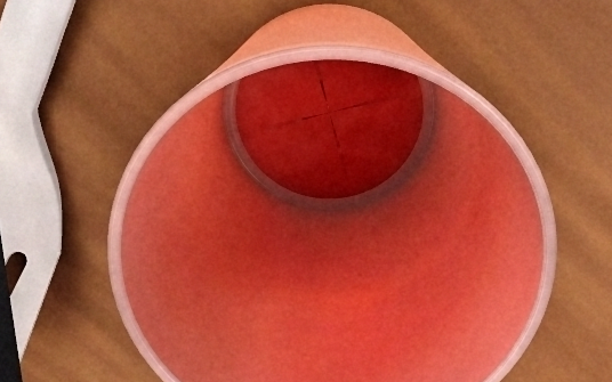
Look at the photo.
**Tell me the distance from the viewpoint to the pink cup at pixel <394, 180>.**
13.1cm.

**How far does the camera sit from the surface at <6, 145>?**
12.7cm.

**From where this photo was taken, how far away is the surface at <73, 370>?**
14.5cm.

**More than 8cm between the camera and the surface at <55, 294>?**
Yes.

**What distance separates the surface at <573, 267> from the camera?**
13.6cm.

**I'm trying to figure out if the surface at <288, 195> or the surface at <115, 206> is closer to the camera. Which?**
The surface at <115, 206>.

